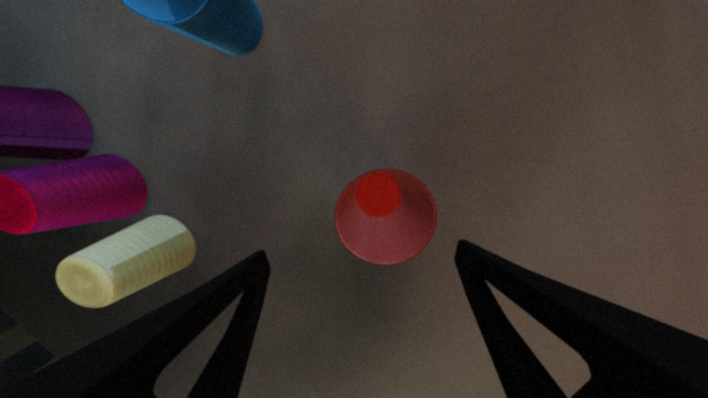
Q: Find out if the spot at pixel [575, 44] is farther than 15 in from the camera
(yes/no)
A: No
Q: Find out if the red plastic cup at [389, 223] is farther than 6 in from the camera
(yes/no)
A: Yes
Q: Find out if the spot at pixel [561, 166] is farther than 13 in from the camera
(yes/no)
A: No
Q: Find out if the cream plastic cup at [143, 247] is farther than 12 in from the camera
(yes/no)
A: No
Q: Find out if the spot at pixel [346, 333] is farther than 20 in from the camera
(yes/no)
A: No
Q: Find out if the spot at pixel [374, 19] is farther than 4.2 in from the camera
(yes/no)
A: Yes
